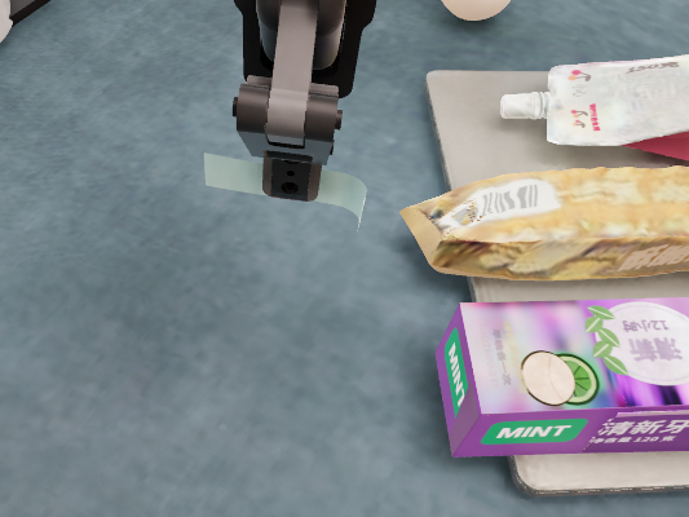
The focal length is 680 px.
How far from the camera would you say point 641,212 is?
361 mm

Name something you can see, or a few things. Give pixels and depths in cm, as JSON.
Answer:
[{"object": "golden orange snack package", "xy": [640, 207], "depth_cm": 36.3}, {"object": "purple carton", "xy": [497, 392], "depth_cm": 28.7}, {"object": "pale curved strip", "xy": [220, 169], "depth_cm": 26.8}]

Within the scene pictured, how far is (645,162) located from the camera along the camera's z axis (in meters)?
0.44

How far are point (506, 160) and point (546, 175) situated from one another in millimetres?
65

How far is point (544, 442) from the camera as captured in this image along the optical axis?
0.31m

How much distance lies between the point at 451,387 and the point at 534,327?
4.7 cm

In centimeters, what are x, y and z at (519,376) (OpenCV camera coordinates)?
(7.4, 5.1, 29.2)

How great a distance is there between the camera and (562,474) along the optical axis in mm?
312

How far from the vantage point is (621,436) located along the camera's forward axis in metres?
0.30

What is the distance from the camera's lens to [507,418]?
0.935 ft

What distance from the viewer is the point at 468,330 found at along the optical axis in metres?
0.30

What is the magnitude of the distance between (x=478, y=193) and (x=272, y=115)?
0.737 ft

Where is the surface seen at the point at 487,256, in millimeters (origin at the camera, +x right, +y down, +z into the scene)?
(74, -1, 354)

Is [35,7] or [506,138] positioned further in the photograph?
[35,7]

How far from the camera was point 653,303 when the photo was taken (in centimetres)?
32.2

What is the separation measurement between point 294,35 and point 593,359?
208 mm

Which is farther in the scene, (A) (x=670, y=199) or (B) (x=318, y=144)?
(A) (x=670, y=199)

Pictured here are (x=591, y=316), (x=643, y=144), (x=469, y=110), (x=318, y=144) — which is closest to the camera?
(x=318, y=144)
